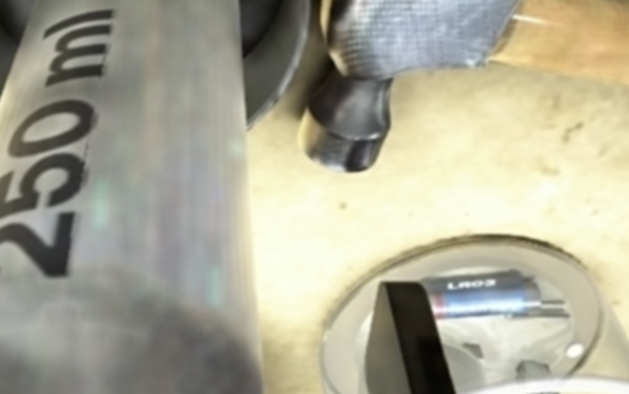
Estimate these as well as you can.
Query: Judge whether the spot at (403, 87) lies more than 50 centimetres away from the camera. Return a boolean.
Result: false
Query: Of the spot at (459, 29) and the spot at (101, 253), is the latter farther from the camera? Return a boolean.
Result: false
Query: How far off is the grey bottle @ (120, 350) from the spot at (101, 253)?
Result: 1.3 centimetres
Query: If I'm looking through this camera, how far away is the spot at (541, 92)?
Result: 25.8 centimetres
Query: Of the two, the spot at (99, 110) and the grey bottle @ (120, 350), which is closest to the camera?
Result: the grey bottle @ (120, 350)
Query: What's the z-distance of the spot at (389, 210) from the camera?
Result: 28.2 centimetres
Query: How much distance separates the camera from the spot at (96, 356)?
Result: 10.0 centimetres
